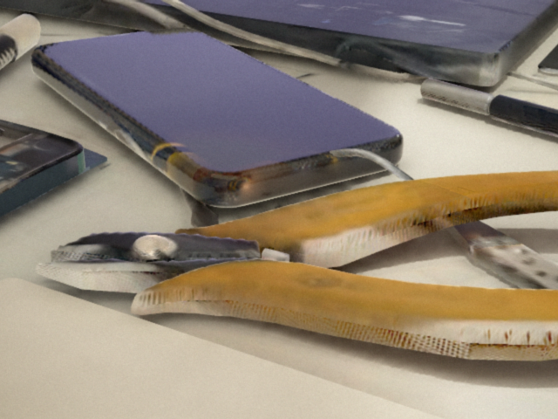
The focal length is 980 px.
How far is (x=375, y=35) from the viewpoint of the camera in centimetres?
38.1

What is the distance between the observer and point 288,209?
255 millimetres

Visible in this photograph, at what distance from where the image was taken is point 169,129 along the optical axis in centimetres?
29.8

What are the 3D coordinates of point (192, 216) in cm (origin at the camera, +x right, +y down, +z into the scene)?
(-2.4, 0.2, 27.0)

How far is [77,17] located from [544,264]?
0.274 m

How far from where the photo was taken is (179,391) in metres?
0.200

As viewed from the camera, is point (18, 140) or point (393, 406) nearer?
point (393, 406)

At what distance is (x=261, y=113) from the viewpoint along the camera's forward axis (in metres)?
0.313

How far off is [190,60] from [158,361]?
0.577 feet

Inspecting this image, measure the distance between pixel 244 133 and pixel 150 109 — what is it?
0.118 ft

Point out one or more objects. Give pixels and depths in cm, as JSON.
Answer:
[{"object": "yellow handled cutters", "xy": [296, 255], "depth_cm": 24.4}, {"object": "white cable", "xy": [260, 39], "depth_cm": 40.1}, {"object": "phone", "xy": [194, 93], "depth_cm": 32.8}]

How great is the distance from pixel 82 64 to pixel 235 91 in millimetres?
61

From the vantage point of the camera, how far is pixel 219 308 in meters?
0.225

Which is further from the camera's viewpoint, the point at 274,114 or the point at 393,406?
the point at 274,114

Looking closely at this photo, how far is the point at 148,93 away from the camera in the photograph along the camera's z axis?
327 mm

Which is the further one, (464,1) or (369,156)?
(464,1)

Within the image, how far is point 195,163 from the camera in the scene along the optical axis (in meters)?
0.275

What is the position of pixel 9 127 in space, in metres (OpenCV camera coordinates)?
(-0.086, -0.026, 0.310)
